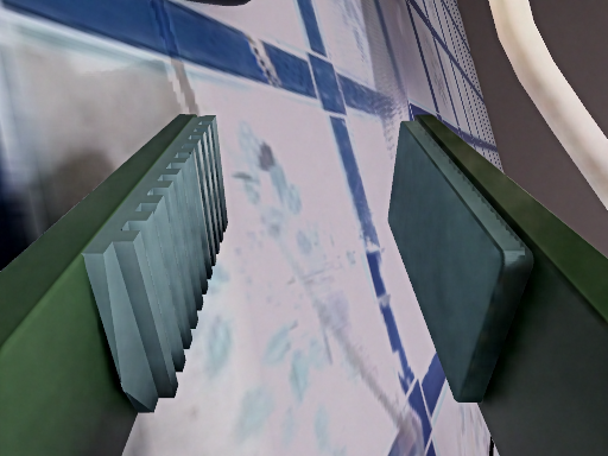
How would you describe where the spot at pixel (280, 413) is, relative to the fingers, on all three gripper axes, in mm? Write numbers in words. Nine millimetres to the left, one hundred two millimetres down, thirteen millimetres forward.
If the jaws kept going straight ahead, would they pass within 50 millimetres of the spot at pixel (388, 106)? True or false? False.
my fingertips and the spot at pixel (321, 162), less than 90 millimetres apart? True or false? False.
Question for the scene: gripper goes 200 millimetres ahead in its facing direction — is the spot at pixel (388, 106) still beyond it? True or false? True.
